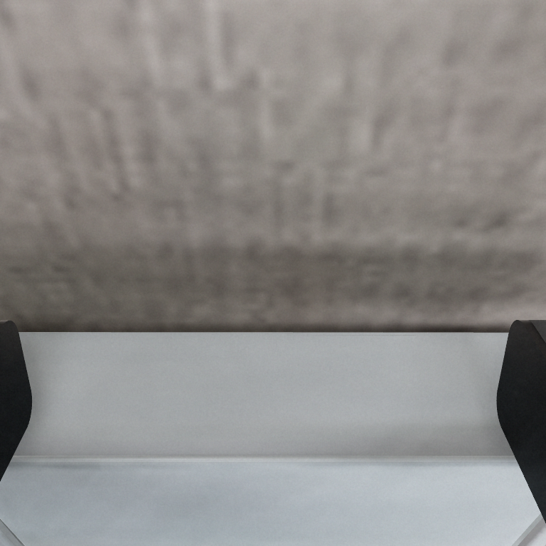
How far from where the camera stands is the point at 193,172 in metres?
0.112

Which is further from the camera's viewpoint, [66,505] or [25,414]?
[66,505]

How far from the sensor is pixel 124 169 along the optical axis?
11.1 cm

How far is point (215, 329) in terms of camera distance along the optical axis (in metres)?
0.148

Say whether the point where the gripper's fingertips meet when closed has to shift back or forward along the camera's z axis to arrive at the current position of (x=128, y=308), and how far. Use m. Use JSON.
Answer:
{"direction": "forward", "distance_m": 0.021}

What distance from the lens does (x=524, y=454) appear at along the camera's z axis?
10.6 cm

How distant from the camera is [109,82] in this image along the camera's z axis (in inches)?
3.86

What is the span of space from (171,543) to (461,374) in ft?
0.264

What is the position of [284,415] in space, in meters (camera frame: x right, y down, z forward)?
(0.002, 0.029, 0.131)

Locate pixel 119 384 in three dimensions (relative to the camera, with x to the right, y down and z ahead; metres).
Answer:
(-0.032, 0.023, 0.136)

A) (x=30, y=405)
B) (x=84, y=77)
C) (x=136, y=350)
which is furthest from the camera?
(x=136, y=350)

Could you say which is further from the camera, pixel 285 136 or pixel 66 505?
pixel 66 505

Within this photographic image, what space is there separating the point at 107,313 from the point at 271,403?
4.2 centimetres

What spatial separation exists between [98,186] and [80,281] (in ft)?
0.092

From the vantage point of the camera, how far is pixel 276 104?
0.101m

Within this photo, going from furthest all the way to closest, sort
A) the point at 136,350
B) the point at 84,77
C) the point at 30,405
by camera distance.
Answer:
the point at 136,350 → the point at 30,405 → the point at 84,77

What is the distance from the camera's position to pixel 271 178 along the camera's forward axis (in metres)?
0.113

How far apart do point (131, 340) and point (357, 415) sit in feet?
0.169

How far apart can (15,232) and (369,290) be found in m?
0.071

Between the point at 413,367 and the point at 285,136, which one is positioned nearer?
the point at 285,136

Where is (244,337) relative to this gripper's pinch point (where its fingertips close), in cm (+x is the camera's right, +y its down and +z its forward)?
(-0.5, 0.1, 2.3)

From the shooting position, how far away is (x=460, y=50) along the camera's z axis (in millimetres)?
94

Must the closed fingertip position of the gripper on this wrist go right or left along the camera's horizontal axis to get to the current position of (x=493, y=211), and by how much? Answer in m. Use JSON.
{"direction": "right", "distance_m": 0.042}

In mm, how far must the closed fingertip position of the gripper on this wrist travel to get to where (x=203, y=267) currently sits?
22

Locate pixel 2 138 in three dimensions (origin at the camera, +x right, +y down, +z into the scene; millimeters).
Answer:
(-44, -22, 106)

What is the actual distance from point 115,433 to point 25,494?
0.024 metres

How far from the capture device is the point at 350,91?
9.9 centimetres
